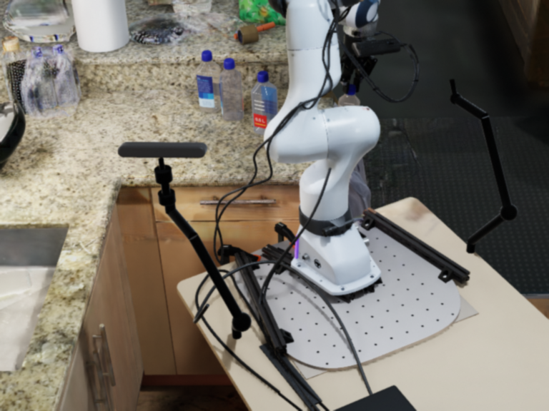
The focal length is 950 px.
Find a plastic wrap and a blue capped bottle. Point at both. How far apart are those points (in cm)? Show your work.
Plastic wrap: pixel (176, 23), depth ≈ 290.9 cm
Blue capped bottle: pixel (236, 96), depth ≈ 267.5 cm
Difference across the image ≈ 31.4 cm
Depth difference = 290.9 - 267.5 = 23.4 cm
Straight-line distance = sqrt(difference across the image^2 + depth difference^2) = sqrt(31.4^2 + 23.4^2) = 39.2 cm
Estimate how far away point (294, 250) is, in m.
2.340
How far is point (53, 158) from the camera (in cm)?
260.3
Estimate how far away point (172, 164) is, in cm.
255.4
